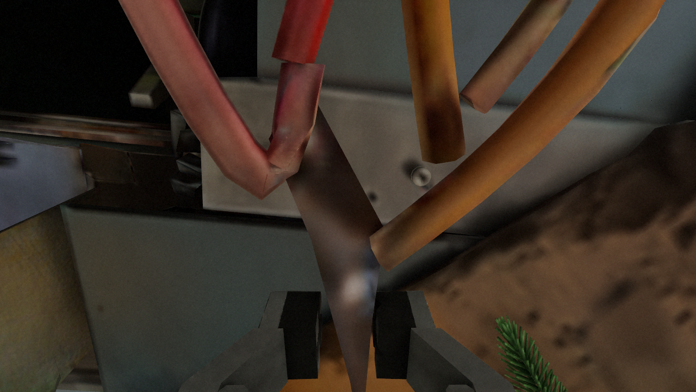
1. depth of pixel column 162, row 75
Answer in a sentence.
The camera sees pixel column 162, row 75 at a depth of 6.9 cm.
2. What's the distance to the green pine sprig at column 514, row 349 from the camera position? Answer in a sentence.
The depth of the green pine sprig at column 514, row 349 is 17.4 cm.
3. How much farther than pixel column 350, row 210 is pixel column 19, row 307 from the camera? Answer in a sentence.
Pixel column 19, row 307 is more remote from the camera than pixel column 350, row 210 by 15.2 cm.
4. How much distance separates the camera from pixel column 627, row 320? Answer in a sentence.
The distance from the camera to pixel column 627, row 320 comes out to 18.3 cm.
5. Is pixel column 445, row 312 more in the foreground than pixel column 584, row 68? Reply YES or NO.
NO.
